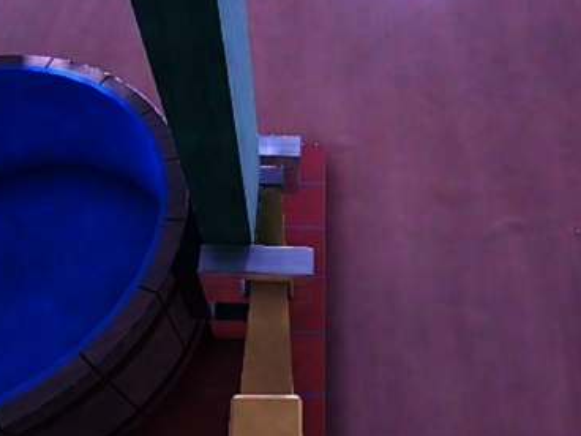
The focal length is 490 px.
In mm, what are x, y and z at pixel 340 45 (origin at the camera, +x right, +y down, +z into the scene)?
(24, -84, 252)

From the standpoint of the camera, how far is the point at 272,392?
0.103 metres

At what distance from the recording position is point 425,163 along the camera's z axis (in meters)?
0.209

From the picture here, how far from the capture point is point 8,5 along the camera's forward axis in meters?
0.268

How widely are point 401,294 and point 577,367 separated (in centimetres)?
6.0

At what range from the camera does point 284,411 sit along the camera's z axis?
0.325ft

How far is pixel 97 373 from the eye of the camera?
0.103m

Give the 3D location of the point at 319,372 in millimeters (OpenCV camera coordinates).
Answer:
(9, 47, 147)

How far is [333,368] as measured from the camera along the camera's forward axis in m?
0.158

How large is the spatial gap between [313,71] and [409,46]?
5.1 cm

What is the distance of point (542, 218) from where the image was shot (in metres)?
0.194

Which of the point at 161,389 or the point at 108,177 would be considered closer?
the point at 161,389

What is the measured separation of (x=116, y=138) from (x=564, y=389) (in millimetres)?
167

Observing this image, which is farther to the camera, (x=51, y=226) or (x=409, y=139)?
(x=409, y=139)

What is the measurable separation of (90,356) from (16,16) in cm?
23.0

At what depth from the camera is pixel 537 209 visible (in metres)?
0.196

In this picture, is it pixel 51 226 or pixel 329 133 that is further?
pixel 329 133
